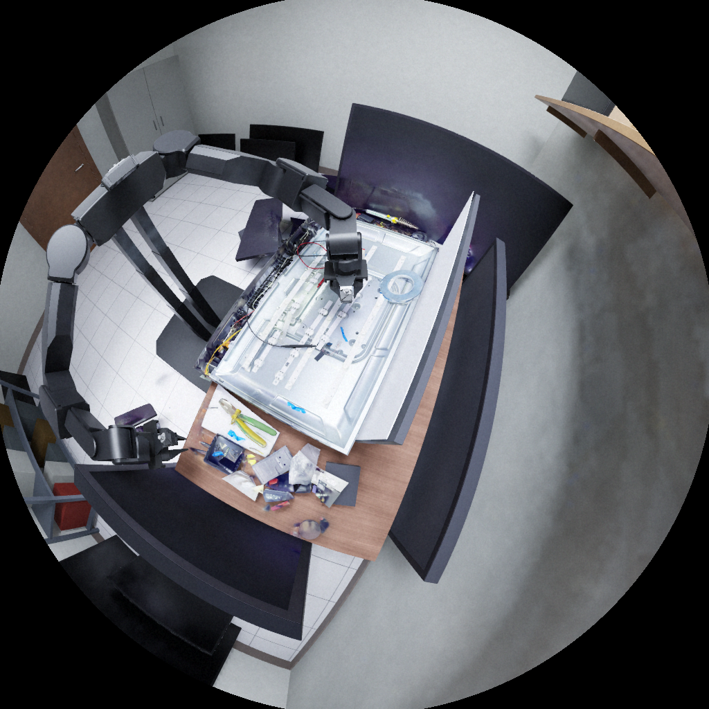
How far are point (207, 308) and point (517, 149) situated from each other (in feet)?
7.94

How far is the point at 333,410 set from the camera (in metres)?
0.61

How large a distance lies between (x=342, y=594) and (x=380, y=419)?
1.45m

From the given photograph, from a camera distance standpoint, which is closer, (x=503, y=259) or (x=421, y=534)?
(x=421, y=534)

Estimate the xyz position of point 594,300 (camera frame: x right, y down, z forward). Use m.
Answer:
(0.691, -0.155, 0.467)

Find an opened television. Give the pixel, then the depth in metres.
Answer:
(326, 367), 0.649 metres

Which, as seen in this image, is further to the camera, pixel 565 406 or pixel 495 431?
pixel 495 431

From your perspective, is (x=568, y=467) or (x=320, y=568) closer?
(x=568, y=467)

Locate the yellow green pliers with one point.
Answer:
(236, 419)

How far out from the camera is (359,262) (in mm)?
512

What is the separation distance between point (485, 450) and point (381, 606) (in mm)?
849

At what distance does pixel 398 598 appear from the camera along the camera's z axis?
60.5cm

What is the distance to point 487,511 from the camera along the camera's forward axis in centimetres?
55.9

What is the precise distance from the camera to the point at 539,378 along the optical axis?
63.5cm

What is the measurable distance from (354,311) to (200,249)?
5.923 ft

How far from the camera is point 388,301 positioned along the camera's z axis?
2.404ft

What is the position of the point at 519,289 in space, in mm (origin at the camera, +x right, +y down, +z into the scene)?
(807, -320, 1002)

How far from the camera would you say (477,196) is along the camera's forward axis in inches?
19.96

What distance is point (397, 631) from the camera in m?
0.45
